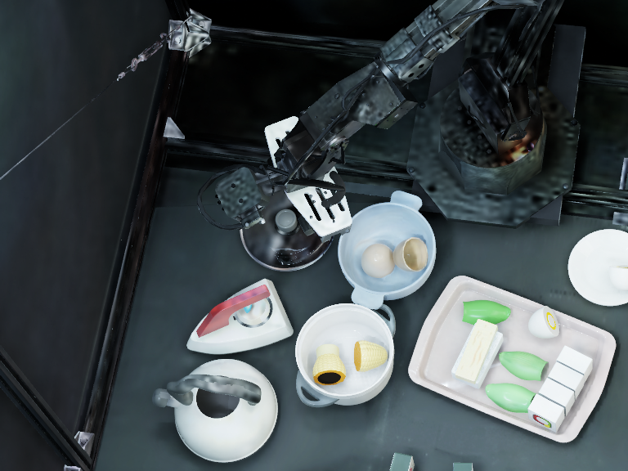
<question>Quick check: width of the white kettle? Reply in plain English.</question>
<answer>The white kettle measures 0.4ft across.</answer>
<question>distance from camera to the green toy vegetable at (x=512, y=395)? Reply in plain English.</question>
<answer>The photo places the green toy vegetable at (x=512, y=395) at a depth of 7.3ft.</answer>
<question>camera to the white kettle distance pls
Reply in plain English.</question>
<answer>The camera sees the white kettle at a depth of 7.5ft.</answer>
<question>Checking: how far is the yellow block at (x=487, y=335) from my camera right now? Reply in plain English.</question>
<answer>The depth of the yellow block at (x=487, y=335) is 7.4ft.</answer>
